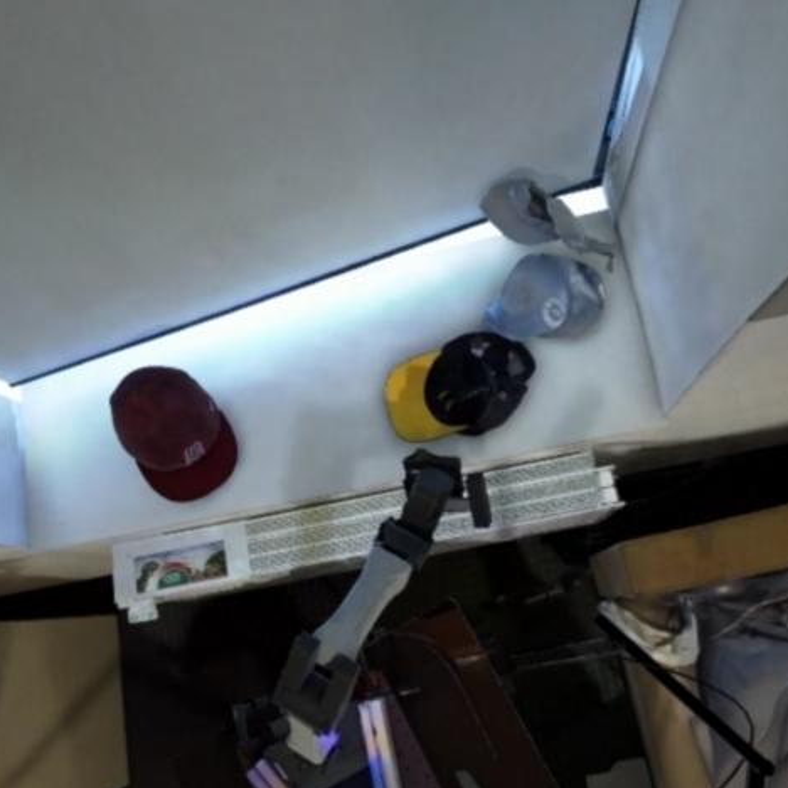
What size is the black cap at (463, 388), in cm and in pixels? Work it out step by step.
True size ≈ 28.9 cm
Edges: (392, 422), (532, 357)
Apparent size = sqrt((532 - 392)^2 + (422 - 357)^2) = 154 px
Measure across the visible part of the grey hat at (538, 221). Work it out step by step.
True size ≈ 26.9 cm
Edges: (490, 189), (612, 270)
Apparent size = sqrt((612 - 490)^2 + (270 - 189)^2) = 146 px
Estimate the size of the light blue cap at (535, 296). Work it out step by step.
True size ≈ 20.7 cm
Edges: (495, 299), (605, 292)
Apparent size = sqrt((605 - 495)^2 + (299 - 292)^2) = 110 px
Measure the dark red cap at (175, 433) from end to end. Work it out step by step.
True size ≈ 28.1 cm
Edges: (131, 371), (214, 489)
Apparent size = sqrt((214 - 131)^2 + (489 - 371)^2) = 144 px
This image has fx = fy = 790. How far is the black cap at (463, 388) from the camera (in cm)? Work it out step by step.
Distance from the camera = focal length * true size / apparent size = 790 * 28.9 / 154 = 148.3 cm
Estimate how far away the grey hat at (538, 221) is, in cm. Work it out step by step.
Distance from the camera = focal length * true size / apparent size = 790 * 26.9 / 146 = 145.6 cm
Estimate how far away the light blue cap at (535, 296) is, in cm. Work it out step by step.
Distance from the camera = focal length * true size / apparent size = 790 * 20.7 / 110 = 148.7 cm
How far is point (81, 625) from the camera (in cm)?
210.6
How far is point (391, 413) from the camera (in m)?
1.499
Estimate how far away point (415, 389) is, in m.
1.500
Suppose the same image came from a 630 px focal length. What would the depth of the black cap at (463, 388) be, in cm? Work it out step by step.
Distance from the camera = focal length * true size / apparent size = 630 * 28.9 / 154 = 118.2 cm
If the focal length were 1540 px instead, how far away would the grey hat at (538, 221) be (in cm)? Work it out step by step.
Distance from the camera = focal length * true size / apparent size = 1540 * 26.9 / 146 = 283.7 cm
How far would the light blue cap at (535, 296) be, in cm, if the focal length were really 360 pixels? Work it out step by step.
Distance from the camera = focal length * true size / apparent size = 360 * 20.7 / 110 = 67.7 cm
